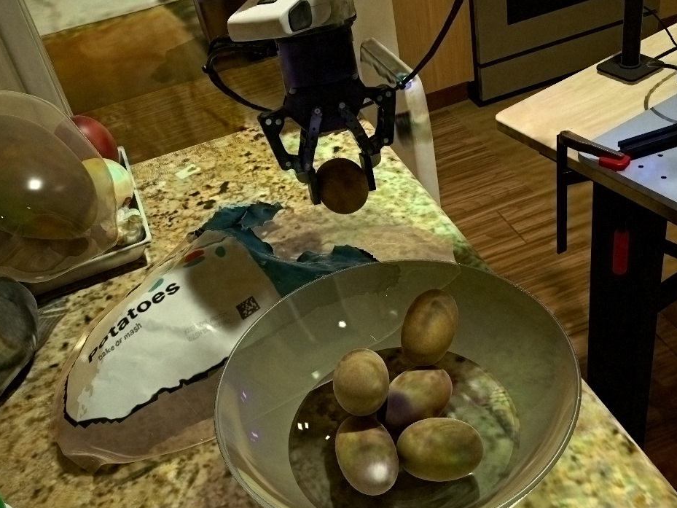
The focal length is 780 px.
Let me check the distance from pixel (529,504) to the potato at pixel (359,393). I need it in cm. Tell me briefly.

roughly 16.5 centimeters

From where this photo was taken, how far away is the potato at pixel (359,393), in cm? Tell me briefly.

Maybe 64.8 centimeters.

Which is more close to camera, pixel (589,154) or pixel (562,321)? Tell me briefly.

The closer one is pixel (589,154).

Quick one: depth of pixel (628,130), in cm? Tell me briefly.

Around 114.3 centimeters.

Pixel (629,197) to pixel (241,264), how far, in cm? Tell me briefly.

About 57.5 centimeters, straight-line.

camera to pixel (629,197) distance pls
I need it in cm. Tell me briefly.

Roughly 106.6 centimeters.

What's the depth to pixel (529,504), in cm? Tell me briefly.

Roughly 63.7 centimeters.

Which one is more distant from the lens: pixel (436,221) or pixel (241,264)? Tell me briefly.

Pixel (436,221), it's more distant.

